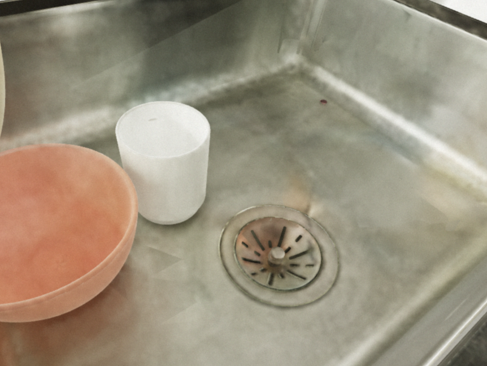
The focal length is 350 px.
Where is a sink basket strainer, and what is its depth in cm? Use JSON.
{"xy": [296, 255], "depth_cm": 35.1}
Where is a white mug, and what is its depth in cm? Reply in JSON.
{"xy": [156, 162], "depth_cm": 26.8}
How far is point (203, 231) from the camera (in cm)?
34.1
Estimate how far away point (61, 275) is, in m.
0.293
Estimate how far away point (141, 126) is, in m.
0.321
